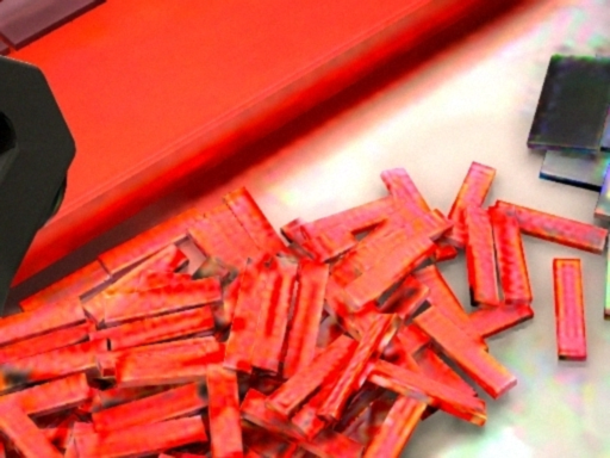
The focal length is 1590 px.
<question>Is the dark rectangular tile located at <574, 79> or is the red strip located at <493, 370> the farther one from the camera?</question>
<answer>the dark rectangular tile</answer>
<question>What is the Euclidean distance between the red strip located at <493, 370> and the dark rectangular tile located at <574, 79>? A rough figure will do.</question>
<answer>10 cm</answer>
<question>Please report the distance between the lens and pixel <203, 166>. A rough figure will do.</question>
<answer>41 cm</answer>
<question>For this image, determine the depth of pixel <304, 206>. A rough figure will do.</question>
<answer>42 cm</answer>
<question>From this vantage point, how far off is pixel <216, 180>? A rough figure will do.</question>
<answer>42 cm</answer>
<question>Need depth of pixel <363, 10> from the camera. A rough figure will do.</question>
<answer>43 cm</answer>
